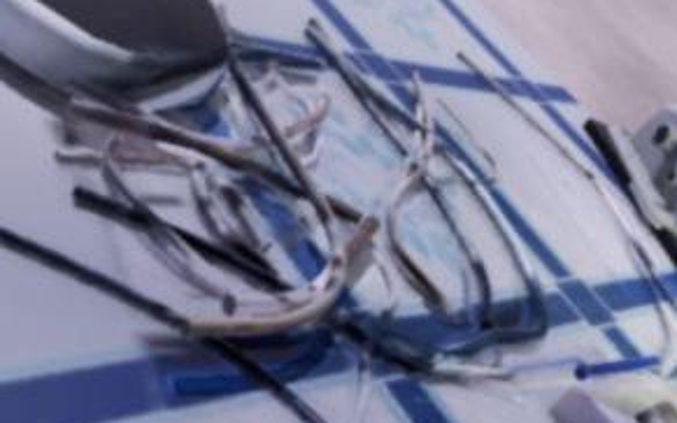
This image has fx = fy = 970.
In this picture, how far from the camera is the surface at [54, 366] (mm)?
Roughly 366 millimetres

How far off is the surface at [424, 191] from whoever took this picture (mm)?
Roughly 643 millimetres

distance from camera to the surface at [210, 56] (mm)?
Roughly 550 millimetres

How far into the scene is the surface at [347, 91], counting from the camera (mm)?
Roughly 698 millimetres

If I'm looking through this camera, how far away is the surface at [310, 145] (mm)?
Roughly 607 millimetres

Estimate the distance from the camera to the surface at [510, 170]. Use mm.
Roughly 753 millimetres

